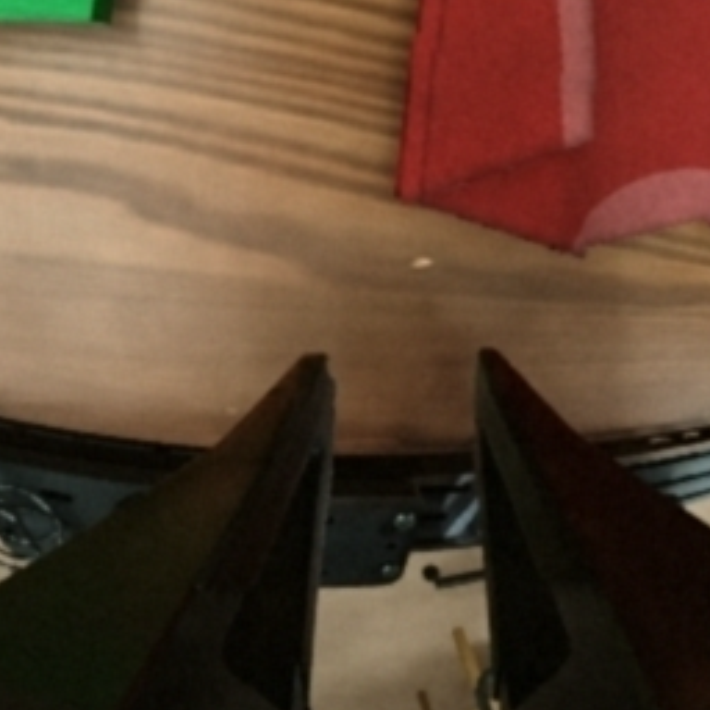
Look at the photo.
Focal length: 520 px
**Please report the distance between the lens and the point at <378, 386>. I need it in mm.**
216 millimeters

**If you stretched a string from the point at <378, 386> straight to the point at <348, 278>, how long would it be? I need it in mm.**
52 millimeters

**How much distance separates the camera from the point at <669, 98>? I need it in mm.**
159 millimeters

**Would the point at <289, 137> be farther from the viewpoint than the point at <348, 278>?**
No

